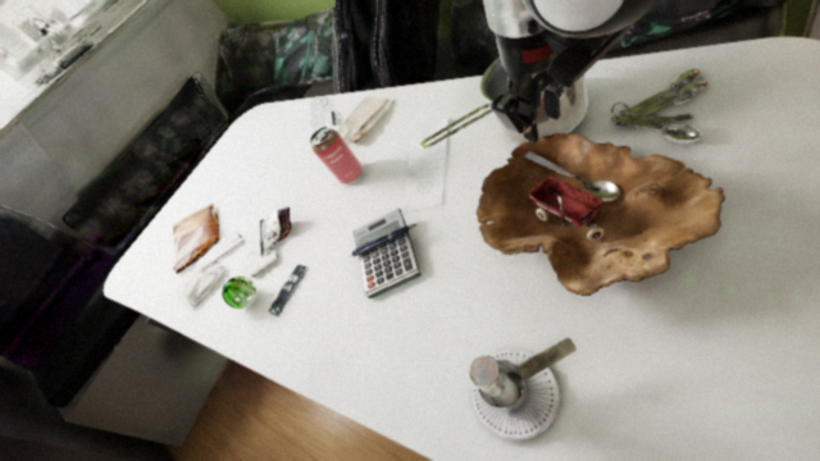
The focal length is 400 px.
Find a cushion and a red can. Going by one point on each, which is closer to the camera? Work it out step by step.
Cushion: at (311, 54), depth ≈ 169.3 cm
Red can: at (328, 144), depth ≈ 81.4 cm
Depths: 81.4 < 169.3
Closer to the camera: red can
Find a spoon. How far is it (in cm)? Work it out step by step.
Location: (596, 187)
Opposite edges: (527, 152), (617, 197)
Apparent size = sqrt((617 - 527)^2 + (197 - 152)^2) = 101 px
Real size ≈ 15.7 cm
Distance from the camera = focal length * real size / apparent size = 400 * 15.7 / 101 = 62.2 cm
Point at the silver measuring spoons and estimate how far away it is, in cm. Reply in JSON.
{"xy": [638, 115], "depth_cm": 64.4}
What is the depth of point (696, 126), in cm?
59.2
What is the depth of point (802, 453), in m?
0.354
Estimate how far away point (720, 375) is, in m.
0.411
